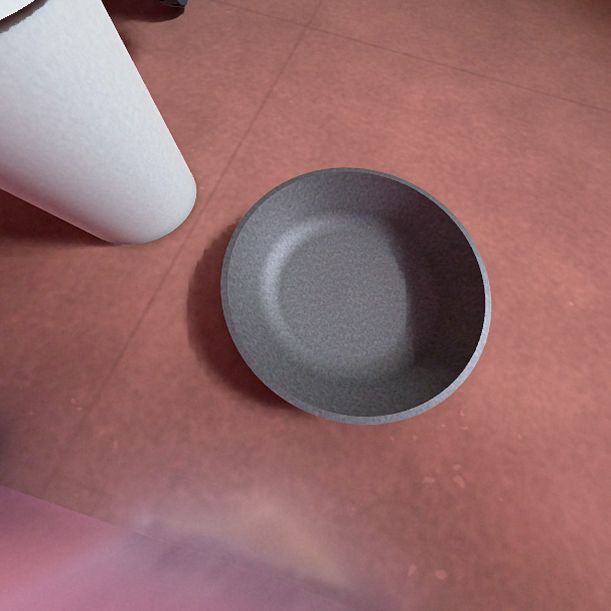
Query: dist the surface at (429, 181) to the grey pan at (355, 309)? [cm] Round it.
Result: 28
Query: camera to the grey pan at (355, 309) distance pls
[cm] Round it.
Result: 26
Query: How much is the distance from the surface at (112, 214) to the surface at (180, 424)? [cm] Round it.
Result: 26
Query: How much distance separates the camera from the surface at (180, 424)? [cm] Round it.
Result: 23
